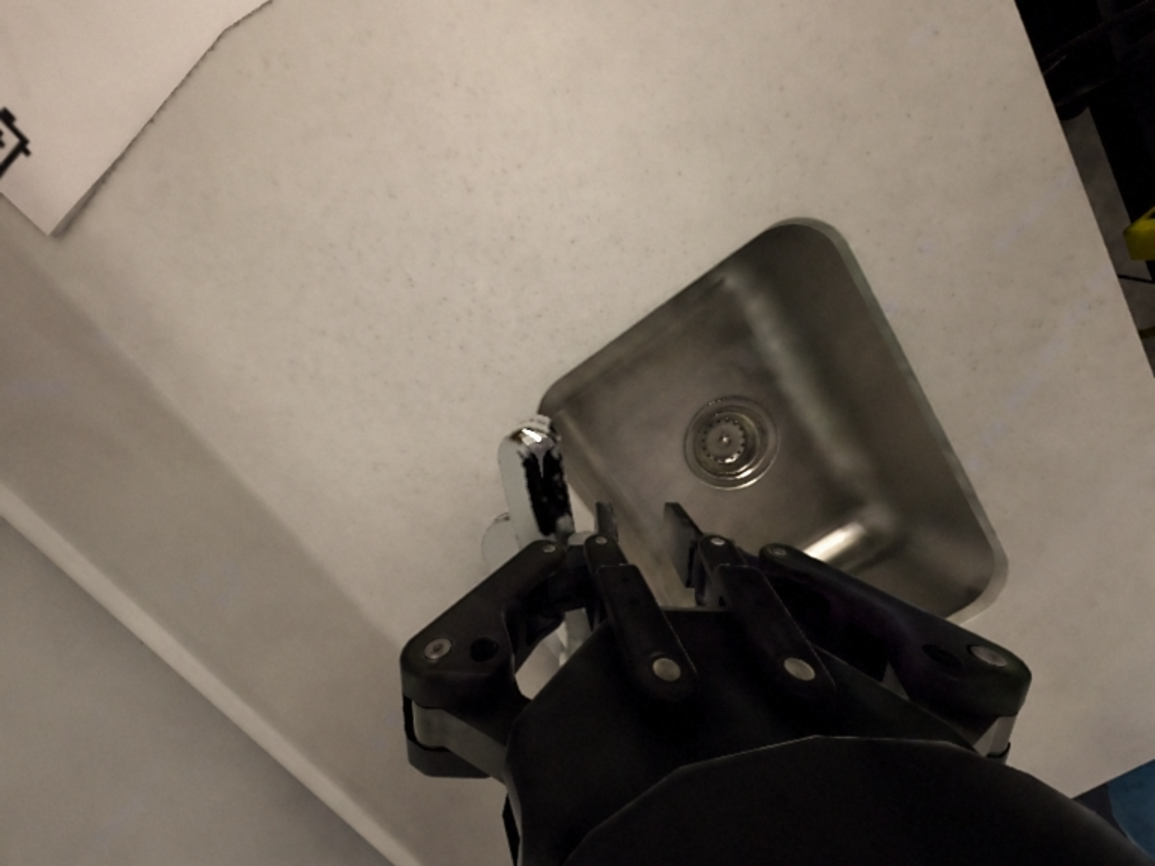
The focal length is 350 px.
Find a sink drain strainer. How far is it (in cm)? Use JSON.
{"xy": [736, 445], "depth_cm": 45.4}
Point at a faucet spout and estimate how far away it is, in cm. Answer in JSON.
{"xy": [540, 471], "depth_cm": 12.7}
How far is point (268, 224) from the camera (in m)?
0.241
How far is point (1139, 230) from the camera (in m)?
0.253
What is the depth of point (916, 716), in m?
0.064
